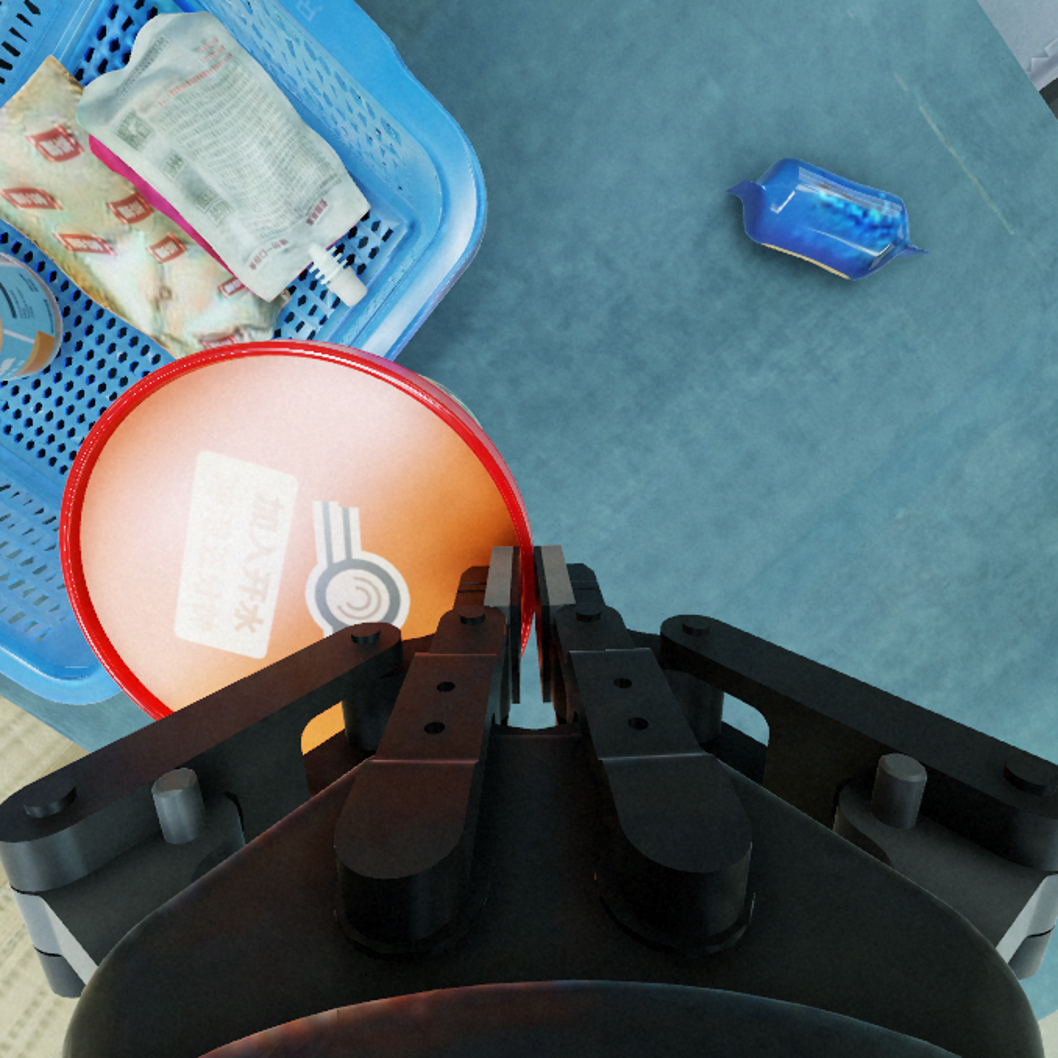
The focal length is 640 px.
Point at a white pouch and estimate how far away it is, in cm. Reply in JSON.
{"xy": [153, 111], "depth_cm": 29.3}
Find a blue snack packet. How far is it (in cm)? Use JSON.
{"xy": [829, 216], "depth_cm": 31.8}
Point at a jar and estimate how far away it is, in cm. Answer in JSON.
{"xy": [35, 348], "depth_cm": 34.6}
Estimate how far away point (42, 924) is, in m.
0.072
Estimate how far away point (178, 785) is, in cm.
7.6
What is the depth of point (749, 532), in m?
0.420
